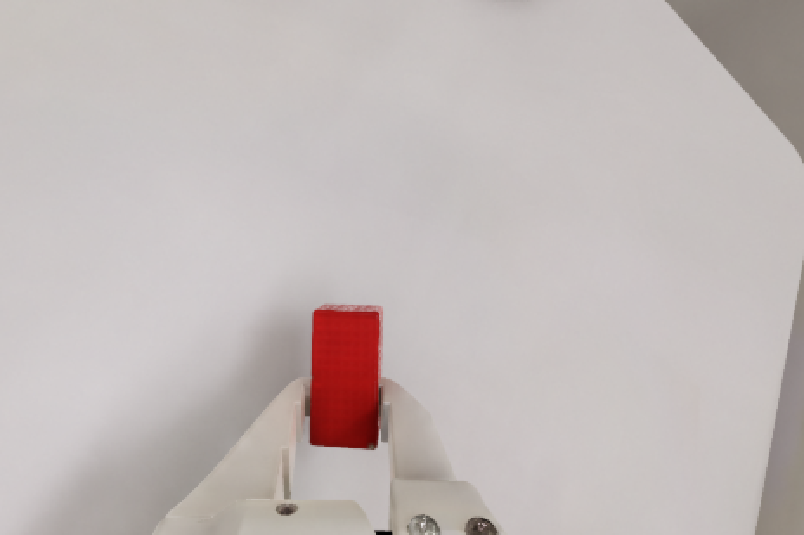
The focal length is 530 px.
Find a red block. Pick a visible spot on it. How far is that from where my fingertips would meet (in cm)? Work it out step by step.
Where the fingertips would meet: at (355, 384), depth ≈ 17.2 cm
Red block: at (340, 421), depth ≈ 15.7 cm
Forward = object depth - fingertip depth = 15.7 - 17.2 = -1.5 cm
Right of the fingertips ≈ -0.5 cm
Down from the fingertips ≈ 0.7 cm
Total distance = √(forward² + right² + down²) = √((-1.5)² + (-0.5)² + 0.7²) = 1.7 cm
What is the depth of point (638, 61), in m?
0.356
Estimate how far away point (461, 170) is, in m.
0.272
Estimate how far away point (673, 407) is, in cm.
30.4
